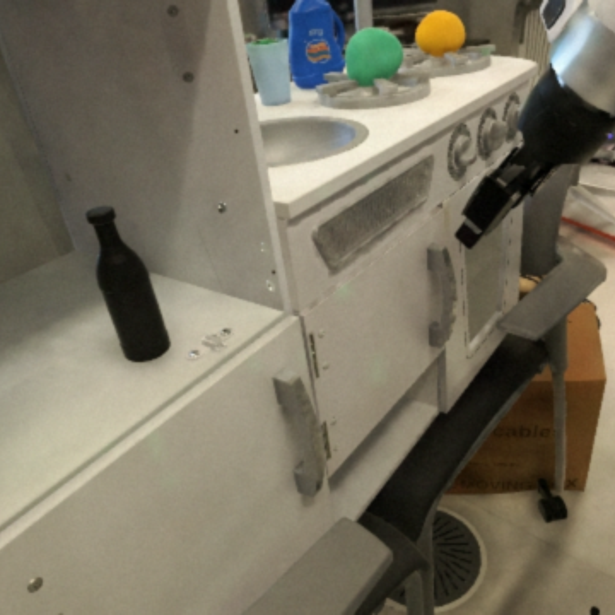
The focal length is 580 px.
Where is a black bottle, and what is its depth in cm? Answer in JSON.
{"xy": [128, 294], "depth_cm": 37.7}
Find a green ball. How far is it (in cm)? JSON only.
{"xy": [364, 50], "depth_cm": 62.6}
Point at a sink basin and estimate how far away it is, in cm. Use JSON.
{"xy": [301, 132], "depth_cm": 61.0}
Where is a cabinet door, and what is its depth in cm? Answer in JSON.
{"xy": [386, 354], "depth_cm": 58.5}
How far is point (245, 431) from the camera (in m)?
0.424
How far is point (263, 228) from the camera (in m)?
0.416
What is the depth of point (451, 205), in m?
0.638
